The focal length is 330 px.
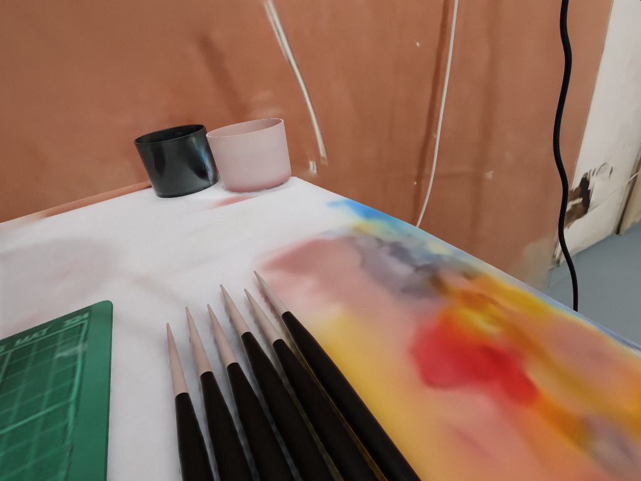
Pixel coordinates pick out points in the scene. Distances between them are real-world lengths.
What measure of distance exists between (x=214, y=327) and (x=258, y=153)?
0.182 metres

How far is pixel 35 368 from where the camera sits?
138 millimetres

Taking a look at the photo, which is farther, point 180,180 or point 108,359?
point 180,180

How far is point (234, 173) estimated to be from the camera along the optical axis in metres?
0.290

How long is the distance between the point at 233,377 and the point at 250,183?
208 millimetres

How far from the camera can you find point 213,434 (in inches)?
3.74

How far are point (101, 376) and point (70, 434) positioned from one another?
23 millimetres

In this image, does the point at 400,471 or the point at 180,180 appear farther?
the point at 180,180

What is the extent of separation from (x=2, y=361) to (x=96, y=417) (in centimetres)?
7.2

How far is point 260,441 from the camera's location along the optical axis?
9.0 centimetres

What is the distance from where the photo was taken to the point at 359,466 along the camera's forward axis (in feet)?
0.268

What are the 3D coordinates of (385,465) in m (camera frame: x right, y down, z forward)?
(0.016, 0.055, 0.082)

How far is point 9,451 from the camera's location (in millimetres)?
107

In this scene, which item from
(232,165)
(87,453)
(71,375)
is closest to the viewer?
(87,453)

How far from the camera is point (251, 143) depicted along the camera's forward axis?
0.276m

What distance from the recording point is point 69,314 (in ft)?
0.553

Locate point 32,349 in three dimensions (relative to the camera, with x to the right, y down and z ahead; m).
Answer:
(-0.130, 0.049, 0.149)
